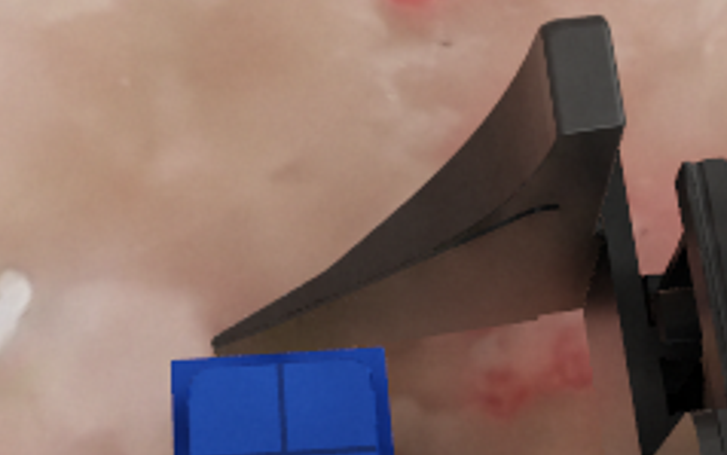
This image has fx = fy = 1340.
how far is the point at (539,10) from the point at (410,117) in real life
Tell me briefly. approx 4.7 cm
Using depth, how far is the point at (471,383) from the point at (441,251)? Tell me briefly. ~8.5 cm
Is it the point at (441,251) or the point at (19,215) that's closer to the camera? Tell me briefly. The point at (441,251) is nearer the lens.
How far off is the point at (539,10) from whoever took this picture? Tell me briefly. Looks like 35.4 cm.
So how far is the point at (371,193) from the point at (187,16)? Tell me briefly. Estimated: 6.8 cm.
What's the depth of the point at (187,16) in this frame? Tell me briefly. Looks like 34.7 cm.
